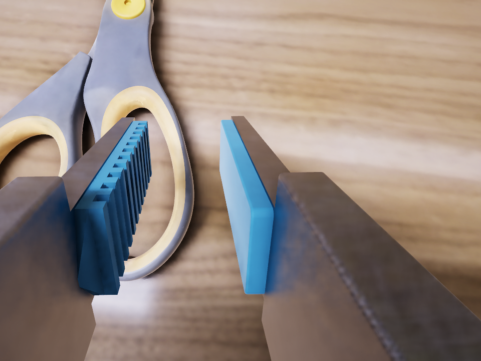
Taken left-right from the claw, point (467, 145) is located 12 centimeters right.
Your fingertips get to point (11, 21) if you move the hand 8 centimeters left, 3 centimeters up and 7 centimeters forward.
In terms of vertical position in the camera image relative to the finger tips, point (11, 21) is further up.
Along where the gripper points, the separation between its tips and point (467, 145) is 3 centimeters.
